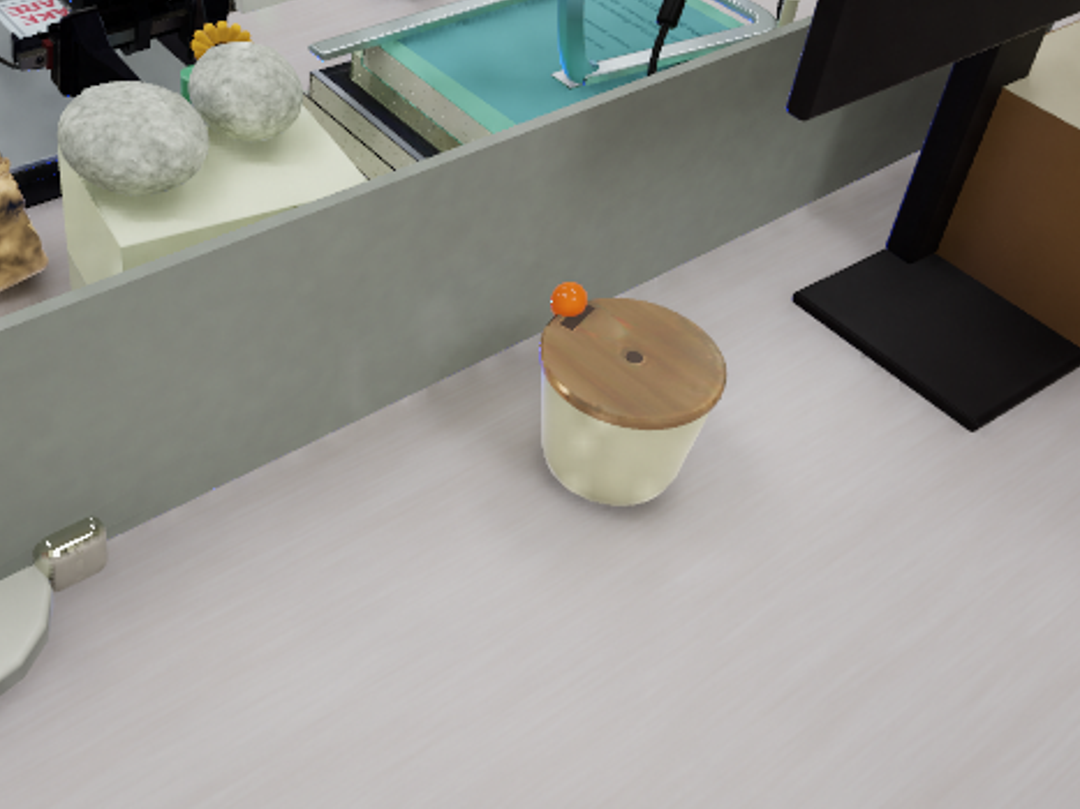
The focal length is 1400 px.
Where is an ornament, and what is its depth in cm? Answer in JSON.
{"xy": [257, 91], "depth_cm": 78.7}
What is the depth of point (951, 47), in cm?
72.3
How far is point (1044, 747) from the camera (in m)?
0.690
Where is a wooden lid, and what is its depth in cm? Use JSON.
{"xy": [614, 340], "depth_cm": 77.3}
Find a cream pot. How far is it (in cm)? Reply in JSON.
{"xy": [657, 461], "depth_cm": 75.6}
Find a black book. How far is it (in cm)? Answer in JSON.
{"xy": [368, 112], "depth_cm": 99.9}
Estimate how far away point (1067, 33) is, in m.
0.967
